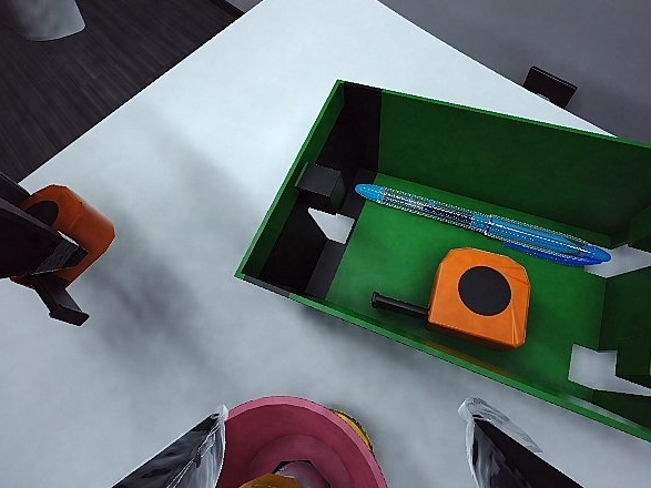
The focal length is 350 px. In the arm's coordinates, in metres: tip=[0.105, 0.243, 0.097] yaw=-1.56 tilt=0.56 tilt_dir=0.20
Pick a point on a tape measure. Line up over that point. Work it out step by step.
Tape measure: pixel (473, 294)
Where the gripper would land: (368, 404)
Error right in the image ≈ 0.057 m
Error up in the image ≈ 0.051 m
Image right, in the arm's axes = (cos(yaw), sin(yaw)) = (cos(-1.56), sin(-1.56)) = (0.011, -1.000)
Image up, in the arm's axes = (-sin(yaw), cos(yaw)) = (1.000, 0.011)
Move = error right × image right + error up × image up = 0.057 × (0.011, -1.000) + 0.051 × (1.000, 0.011) = (0.052, -0.056) m
Goal = tip + move = (0.105, 0.243) + (0.052, -0.056) = (0.157, 0.187) m
Length of the move = √(0.052² + (-0.056)²) = 0.076 m
Already lined up (within 0.02 m)? 0.076 ≥ 0.02, so no
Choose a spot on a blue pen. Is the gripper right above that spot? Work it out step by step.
Blue pen: pixel (412, 201)
Where the gripper would land: (368, 404)
Error right in the image ≈ 0.031 m
Error up in the image ≈ 0.116 m
Image right, in the arm's axes = (cos(yaw), sin(yaw)) = (cos(-1.56), sin(-1.56)) = (0.011, -1.000)
Image up, in the arm's axes = (-sin(yaw), cos(yaw)) = (1.000, 0.011)
Move = error right × image right + error up × image up = 0.031 × (0.011, -1.000) + 0.116 × (1.000, 0.011) = (0.116, -0.030) m
Goal = tip + move = (0.105, 0.243) + (0.116, -0.030) = (0.221, 0.213) m
Length of the move = √(0.116² + (-0.030)²) = 0.120 m
Lined up (within 0.02 m)? 0.120 ≥ 0.02, so no
